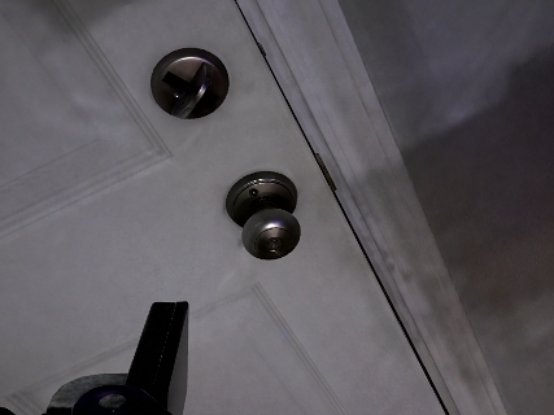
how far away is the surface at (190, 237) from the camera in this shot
~70.0 cm

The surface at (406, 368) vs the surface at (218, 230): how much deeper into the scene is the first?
~18.8 cm

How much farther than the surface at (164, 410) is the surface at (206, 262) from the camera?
~61.4 cm

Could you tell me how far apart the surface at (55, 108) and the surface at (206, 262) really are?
~21.6 cm

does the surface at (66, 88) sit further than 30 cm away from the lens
yes

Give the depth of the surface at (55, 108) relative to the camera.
~59.3 cm

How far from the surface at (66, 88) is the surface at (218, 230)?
~19.6 cm

